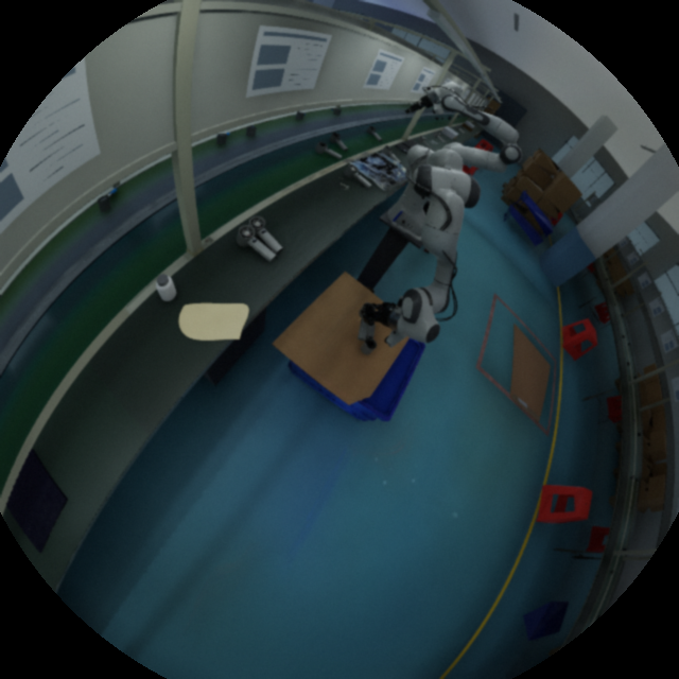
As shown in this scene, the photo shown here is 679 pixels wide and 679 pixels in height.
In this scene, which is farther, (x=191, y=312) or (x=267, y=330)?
(x=267, y=330)

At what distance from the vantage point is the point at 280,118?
1.341m

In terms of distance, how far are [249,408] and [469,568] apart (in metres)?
1.931

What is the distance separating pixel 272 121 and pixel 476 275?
2.325m

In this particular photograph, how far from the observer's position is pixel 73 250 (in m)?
0.605

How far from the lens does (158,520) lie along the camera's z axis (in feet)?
2.970

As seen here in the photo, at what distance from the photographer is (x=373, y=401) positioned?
3.971 feet

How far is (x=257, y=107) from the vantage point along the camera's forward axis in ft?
1.627

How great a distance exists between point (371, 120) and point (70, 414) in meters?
2.725

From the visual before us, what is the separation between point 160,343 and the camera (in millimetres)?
627

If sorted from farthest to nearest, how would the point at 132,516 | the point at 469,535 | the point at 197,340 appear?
1. the point at 469,535
2. the point at 132,516
3. the point at 197,340

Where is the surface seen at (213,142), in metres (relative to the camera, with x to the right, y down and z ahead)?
(-0.696, -1.089, 1.047)

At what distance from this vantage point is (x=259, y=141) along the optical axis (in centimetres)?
114.3

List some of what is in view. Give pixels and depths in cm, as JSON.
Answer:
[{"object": "handheld fan", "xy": [250, 240], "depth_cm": 80.0}, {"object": "flat cream sheet", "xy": [221, 325], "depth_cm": 70.6}]

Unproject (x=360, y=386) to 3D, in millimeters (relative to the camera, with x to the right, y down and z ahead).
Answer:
(88, 201, 1104)

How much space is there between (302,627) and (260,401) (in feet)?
4.711

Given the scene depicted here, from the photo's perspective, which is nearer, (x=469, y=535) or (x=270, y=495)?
(x=270, y=495)

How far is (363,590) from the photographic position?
3.406 ft
